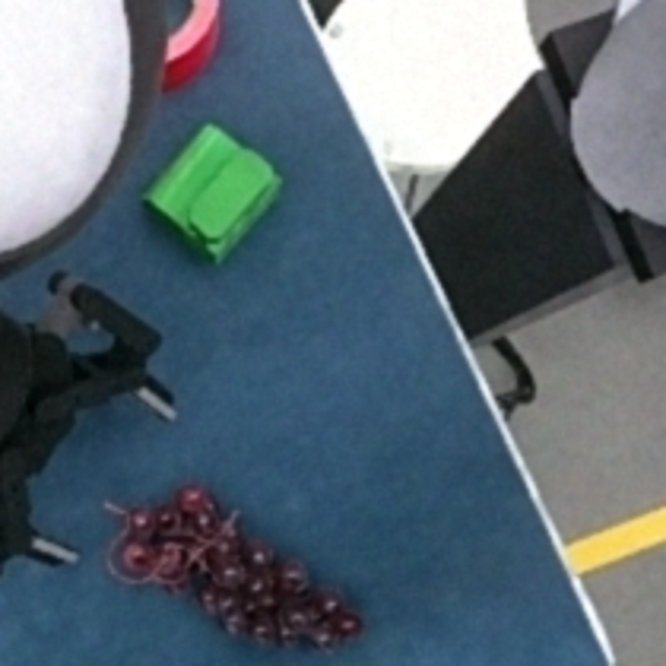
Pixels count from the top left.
distance from camera to the green toy block at pixel (223,191): 484 millimeters
nearer to lens (the dark red grapes at pixel (226,604) / the spot at pixel (20,93)): the spot at pixel (20,93)
line length the green toy block at pixel (223,191) to the spot at pixel (163,267): 66 millimeters
true distance the dark red grapes at pixel (226,604) to the spot at pixel (391,534): 115 millimeters
the spot at pixel (391,534) depth estimate: 506 millimeters
the spot at pixel (616,7) depth estimate: 572 millimeters
the spot at pixel (103,337)–the spot at pixel (302,299) distance: 130 millimeters
distance camera to the spot at pixel (264,359): 512 millimeters
